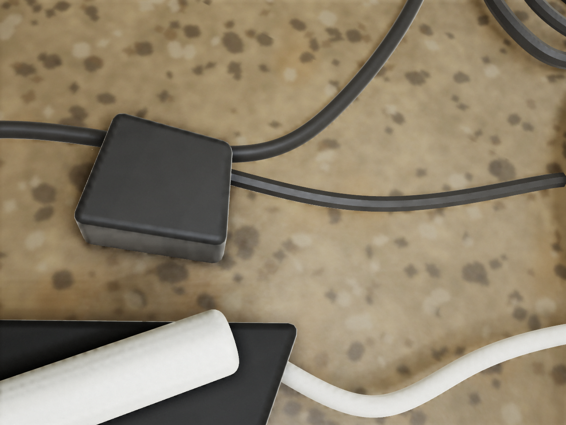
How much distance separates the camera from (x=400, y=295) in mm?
214

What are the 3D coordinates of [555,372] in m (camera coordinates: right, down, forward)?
(0.093, 0.055, 0.212)

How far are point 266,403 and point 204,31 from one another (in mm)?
148

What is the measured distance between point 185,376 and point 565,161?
17.7 cm

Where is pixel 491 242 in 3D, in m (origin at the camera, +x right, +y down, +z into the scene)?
(0.076, 0.011, 0.227)

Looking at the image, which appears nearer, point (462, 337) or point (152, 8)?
point (462, 337)

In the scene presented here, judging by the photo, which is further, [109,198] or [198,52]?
[198,52]

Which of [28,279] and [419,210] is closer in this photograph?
[28,279]

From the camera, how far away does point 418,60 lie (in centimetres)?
25.3

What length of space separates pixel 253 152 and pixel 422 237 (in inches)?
2.68

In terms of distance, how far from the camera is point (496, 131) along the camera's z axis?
0.245 meters

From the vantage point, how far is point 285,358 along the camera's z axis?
0.543ft

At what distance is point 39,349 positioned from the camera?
15.7cm

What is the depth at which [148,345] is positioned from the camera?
146mm

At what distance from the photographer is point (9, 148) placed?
21.3 cm

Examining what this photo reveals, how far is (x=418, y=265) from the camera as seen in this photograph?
0.219 m

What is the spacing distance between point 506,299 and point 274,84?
0.117 metres
